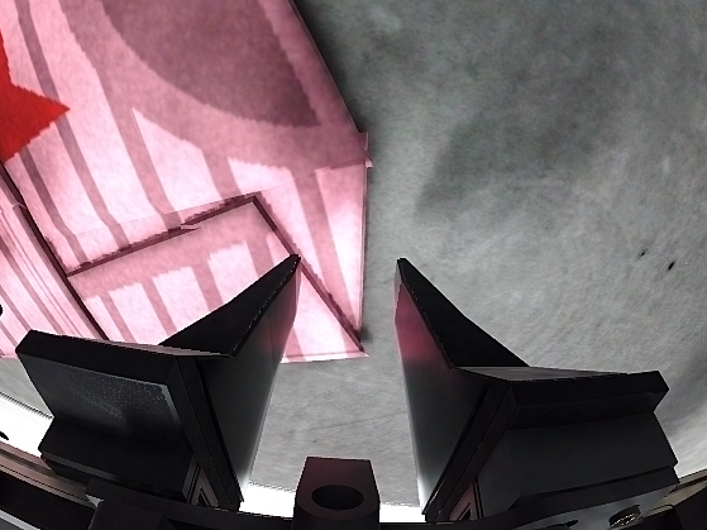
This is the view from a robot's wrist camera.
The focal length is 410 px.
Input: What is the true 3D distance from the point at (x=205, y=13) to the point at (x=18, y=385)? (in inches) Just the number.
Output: 11.5
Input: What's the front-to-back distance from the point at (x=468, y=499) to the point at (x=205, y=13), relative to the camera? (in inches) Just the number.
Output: 1.4
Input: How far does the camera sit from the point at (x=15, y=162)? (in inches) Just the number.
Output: 4.7
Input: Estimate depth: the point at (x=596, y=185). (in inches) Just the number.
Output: 5.3
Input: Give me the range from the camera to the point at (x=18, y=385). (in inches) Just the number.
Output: 8.8
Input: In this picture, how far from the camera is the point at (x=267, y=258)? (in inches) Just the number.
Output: 5.6
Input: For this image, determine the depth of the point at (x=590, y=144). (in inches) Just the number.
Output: 5.0
